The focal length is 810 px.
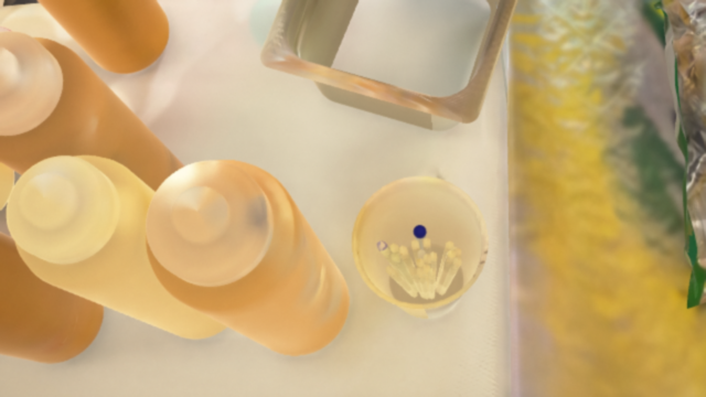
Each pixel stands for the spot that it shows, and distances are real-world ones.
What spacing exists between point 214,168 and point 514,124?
0.338 meters

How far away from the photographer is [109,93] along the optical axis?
528 mm

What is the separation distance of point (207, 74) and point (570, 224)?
0.353m

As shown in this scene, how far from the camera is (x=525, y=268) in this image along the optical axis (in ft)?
2.139

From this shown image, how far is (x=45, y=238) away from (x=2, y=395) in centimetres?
32.0

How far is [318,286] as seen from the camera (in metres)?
0.525

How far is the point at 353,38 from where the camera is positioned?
0.744m

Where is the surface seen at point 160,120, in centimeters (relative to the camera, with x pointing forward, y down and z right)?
(74.2, -7.1, -17.7)

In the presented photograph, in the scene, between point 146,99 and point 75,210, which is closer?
point 75,210

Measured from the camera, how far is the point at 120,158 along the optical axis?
1.784ft

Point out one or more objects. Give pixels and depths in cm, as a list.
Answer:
- sticks (427, 272): 52.6 cm
- rectangular container (295, 28): 65.6 cm
- sauce bottle (295, 318): 52.2 cm

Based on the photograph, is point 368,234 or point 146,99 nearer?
point 368,234

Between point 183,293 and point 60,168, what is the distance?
0.318 ft

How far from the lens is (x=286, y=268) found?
44.3 cm

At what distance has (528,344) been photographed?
634mm

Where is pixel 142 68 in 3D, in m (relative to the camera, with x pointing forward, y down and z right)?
(0.755, -0.121, -0.197)

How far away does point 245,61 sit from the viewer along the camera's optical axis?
75.0cm

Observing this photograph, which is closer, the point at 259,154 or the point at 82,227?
the point at 82,227
